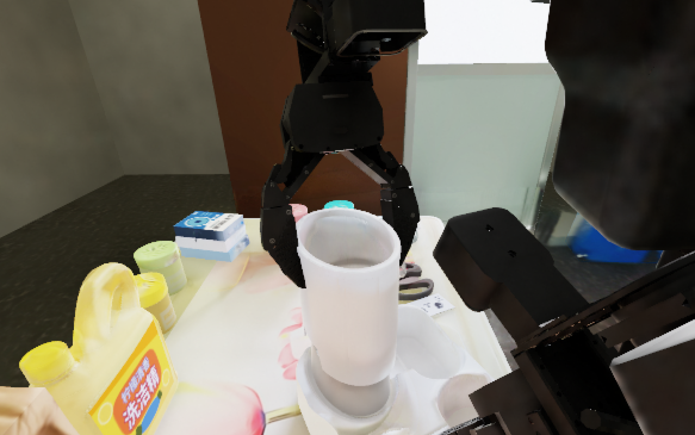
- What's the difference between how far the white container at (349, 256) is and how far the surface at (321, 94) is from the camera?
- 113 millimetres
- Estimate how far from the lens the blue white box at (218, 244) is.
- 678 millimetres
- In this image, is the surface at (441, 343) over 200 millimetres away from the camera?
- yep
- Is the surface at (578, 182) located more distant from the camera compared to the surface at (656, 162)?
- yep
- What's the range from the camera to the surface at (560, 135)?
- 415 millimetres
